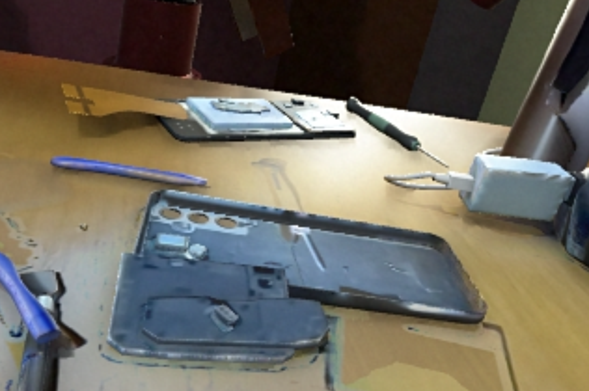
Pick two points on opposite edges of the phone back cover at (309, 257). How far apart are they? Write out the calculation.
True size ≈ 17.7 cm
Endpoints: (140, 229), (475, 285)
Size in pixels = √((475 − 140)² + (285 − 229)²) = 340 px
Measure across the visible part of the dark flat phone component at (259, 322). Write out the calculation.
True size ≈ 7.6 cm
Endpoints: (143, 320), (329, 324)
Size in pixels = √((329 − 143)² + (324 − 320)²) = 186 px
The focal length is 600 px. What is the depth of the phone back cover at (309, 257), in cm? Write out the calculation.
Distance = focal length × true size ÷ size in pixels = 600 × 17.7 ÷ 340 = 31.2 cm
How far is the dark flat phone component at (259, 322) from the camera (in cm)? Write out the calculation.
Distance = focal length × true size ÷ size in pixels = 600 × 7.6 ÷ 186 = 24.5 cm
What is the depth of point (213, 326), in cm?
23.6
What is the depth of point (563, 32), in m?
0.47
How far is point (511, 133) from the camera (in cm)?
50.6
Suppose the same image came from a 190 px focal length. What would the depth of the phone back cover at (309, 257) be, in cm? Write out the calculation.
Distance = focal length × true size ÷ size in pixels = 190 × 17.7 ÷ 340 = 9.9 cm
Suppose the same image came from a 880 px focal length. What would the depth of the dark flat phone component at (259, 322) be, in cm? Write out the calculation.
Distance = focal length × true size ÷ size in pixels = 880 × 7.6 ÷ 186 = 36.0 cm
